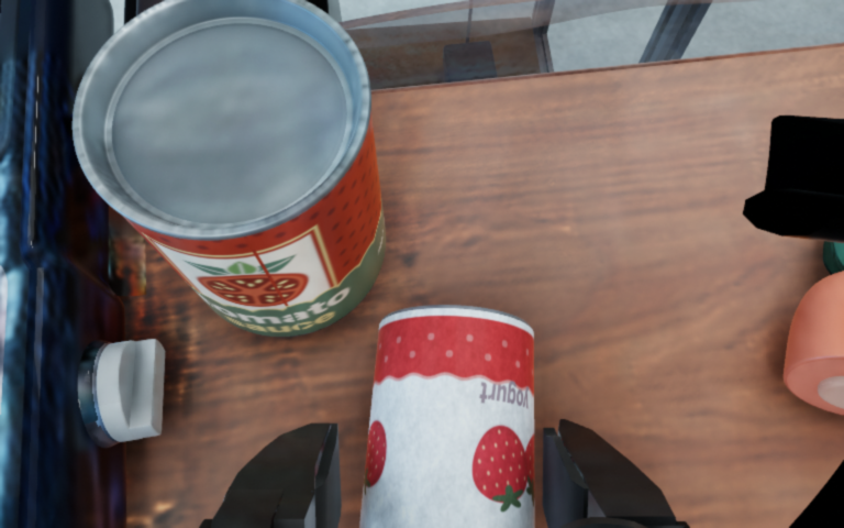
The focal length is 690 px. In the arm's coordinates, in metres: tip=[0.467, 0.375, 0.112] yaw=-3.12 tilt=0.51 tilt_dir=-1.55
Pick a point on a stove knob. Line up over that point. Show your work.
Stove knob: pixel (131, 413)
Where the gripper would land: (438, 480)
Error right in the picture ≈ -0.084 m
Error up in the picture ≈ 0.016 m
Picture right, in the arm's axes = (cos(yaw), sin(yaw)) = (cos(-3.12), sin(-3.12)) = (-1.000, -0.022)
Picture up, in the arm's axes = (-sin(yaw), cos(yaw)) = (0.022, -1.000)
Move = error right · picture right + error up · picture up = -0.084 · (-1.000, -0.022) + 0.016 · (0.022, -1.000) = (0.084, -0.014) m
Goal = tip + move = (0.467, 0.375) + (0.084, -0.014) = (0.551, 0.361) m
Distance to move = √(0.084² + (-0.014)²) = 0.085 m
Lined up before the move (within 0.02 m)? 0.085 ≥ 0.02, so no
